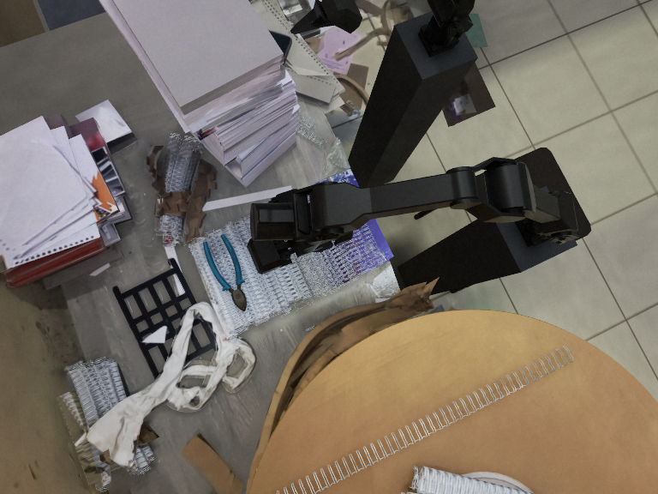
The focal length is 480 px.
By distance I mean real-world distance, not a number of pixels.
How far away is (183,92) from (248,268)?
1.355ft

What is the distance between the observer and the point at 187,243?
3.081 ft

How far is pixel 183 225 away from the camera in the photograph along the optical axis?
930 mm

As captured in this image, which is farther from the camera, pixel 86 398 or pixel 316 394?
pixel 86 398

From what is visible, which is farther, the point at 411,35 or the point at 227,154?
the point at 411,35

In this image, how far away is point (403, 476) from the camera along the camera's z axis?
513 millimetres

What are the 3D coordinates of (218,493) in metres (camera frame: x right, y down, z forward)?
(-0.199, 0.442, 0.866)

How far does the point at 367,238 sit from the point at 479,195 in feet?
2.00

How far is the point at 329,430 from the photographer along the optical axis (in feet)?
1.69

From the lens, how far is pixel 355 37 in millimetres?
2025

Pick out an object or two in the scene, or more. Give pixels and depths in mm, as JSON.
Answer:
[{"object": "white cloth rag", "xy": [110, 434], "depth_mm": 775}]

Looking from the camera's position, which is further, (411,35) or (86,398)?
(411,35)

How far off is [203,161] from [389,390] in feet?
2.08

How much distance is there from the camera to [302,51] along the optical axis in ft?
3.33

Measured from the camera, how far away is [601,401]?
1.770 ft

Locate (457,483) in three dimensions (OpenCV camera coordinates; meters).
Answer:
(0.132, 0.241, 0.493)

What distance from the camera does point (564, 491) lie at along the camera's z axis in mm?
521

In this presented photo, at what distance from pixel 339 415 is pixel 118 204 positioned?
0.59 meters
